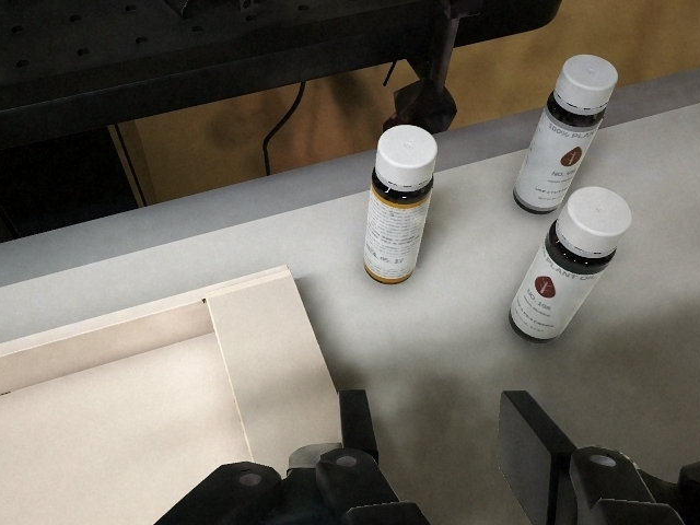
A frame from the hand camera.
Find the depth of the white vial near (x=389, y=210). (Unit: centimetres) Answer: approximately 24.1 cm
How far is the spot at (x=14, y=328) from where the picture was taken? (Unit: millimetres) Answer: approximately 267 mm
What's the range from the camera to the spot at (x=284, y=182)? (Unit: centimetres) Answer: approximately 32.7 cm
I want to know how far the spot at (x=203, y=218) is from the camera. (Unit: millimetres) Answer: approximately 307 mm
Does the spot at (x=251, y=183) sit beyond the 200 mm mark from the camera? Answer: yes
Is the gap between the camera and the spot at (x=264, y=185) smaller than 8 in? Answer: no
